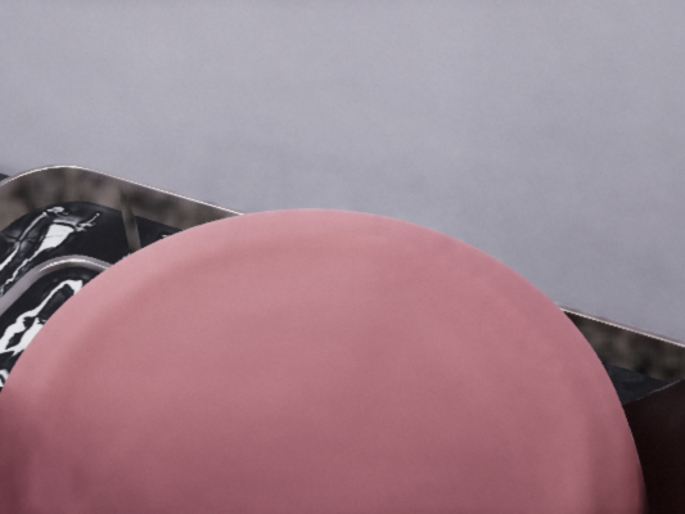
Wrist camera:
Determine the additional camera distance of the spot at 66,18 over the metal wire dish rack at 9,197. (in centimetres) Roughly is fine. 11 cm
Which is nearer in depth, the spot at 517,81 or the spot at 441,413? the spot at 441,413
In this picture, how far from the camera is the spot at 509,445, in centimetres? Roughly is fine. 7 cm
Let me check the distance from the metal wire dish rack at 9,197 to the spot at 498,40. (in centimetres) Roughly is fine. 16 cm
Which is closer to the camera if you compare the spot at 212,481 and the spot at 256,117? the spot at 212,481
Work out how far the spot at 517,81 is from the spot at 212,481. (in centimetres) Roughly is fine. 26 cm
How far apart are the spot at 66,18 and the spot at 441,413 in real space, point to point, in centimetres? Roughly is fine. 34 cm
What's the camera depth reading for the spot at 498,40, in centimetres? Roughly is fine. 30 cm
